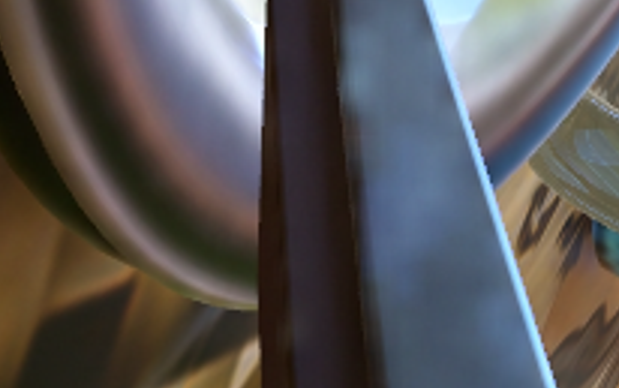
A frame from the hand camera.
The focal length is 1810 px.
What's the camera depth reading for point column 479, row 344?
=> Approximately 68 mm.
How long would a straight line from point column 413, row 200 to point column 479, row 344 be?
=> Approximately 8 mm.
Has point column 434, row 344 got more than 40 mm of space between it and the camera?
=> Yep.
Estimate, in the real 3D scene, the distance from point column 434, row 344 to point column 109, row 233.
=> Approximately 83 mm.
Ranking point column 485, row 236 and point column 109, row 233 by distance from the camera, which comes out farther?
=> Point column 109, row 233.
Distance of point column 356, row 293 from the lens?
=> Approximately 71 mm.
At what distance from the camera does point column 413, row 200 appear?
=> Approximately 74 mm.
